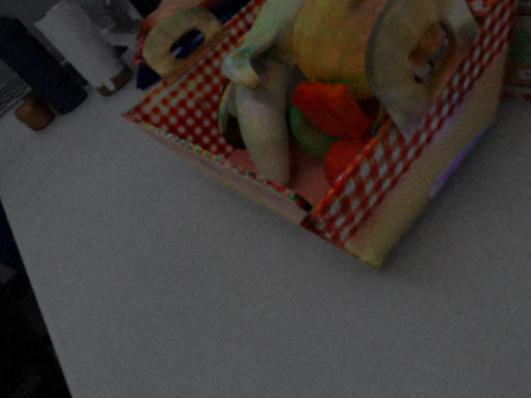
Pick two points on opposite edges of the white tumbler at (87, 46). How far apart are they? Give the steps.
Real size: about 7.5 cm
Edge pixels: (69, 61), (103, 34)
Apparent size = sqrt((103 - 69)^2 + (61 - 34)^2) = 43 px
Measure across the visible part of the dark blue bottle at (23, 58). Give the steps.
Real size: about 7.2 cm
Edge pixels: (12, 70), (40, 42)
Apparent size = sqrt((40 - 12)^2 + (70 - 42)^2) = 40 px
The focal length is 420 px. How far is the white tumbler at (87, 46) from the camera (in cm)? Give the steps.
Distance = focal length * real size / apparent size = 420 * 7.5 / 43 = 73.3 cm
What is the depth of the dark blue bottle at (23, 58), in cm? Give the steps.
Distance = focal length * real size / apparent size = 420 * 7.2 / 40 = 75.6 cm
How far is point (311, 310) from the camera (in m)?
0.264
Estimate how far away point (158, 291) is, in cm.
34.6
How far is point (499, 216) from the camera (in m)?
0.247
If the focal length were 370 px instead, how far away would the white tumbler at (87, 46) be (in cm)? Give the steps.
Distance = focal length * real size / apparent size = 370 * 7.5 / 43 = 64.5 cm
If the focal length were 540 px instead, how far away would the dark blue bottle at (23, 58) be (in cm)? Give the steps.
Distance = focal length * real size / apparent size = 540 * 7.2 / 40 = 97.2 cm
